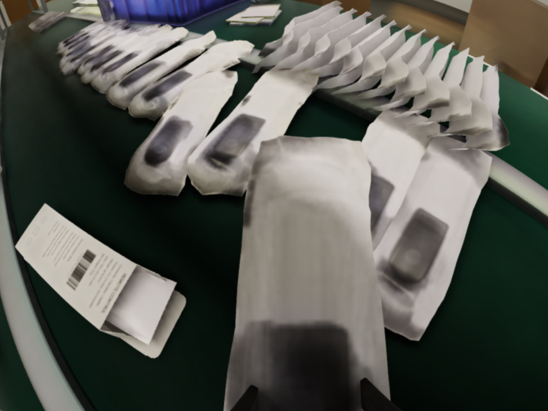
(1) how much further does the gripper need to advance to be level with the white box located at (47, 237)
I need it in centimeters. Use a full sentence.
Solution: Projected onto the approach axis, the distance from the fingertips to the white box located at (47, 237) comes to 9.9 centimetres.
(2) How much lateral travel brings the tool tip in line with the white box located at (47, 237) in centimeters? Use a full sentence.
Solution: Relative to the jaws, the side-to-side position of the white box located at (47, 237) is 24.5 centimetres left.
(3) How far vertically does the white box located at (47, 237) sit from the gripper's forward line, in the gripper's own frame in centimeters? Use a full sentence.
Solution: In the wrist camera image, the vertical offset of the white box located at (47, 237) from the gripper's pointing line is 3.0 centimetres up.
